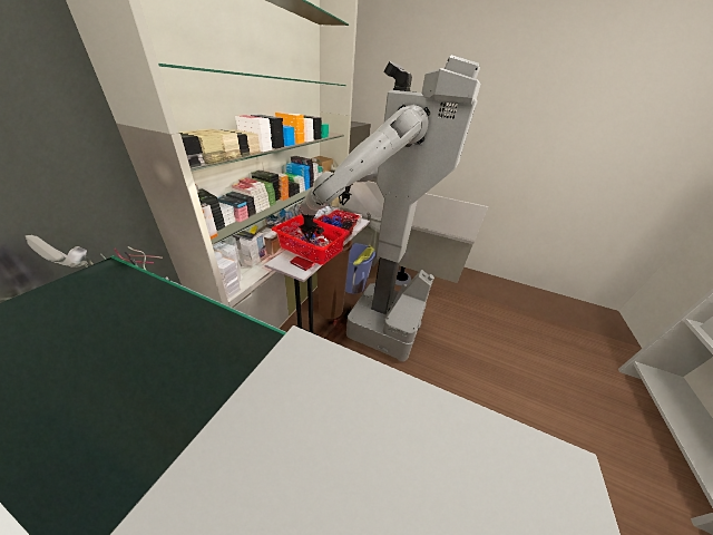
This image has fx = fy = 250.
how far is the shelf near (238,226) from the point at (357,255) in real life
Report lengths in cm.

about 130 cm

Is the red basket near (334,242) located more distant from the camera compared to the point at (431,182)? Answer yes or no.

yes

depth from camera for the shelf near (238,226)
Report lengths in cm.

about 136 cm

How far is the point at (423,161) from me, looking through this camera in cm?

about 123 cm

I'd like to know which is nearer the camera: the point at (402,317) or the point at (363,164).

the point at (363,164)

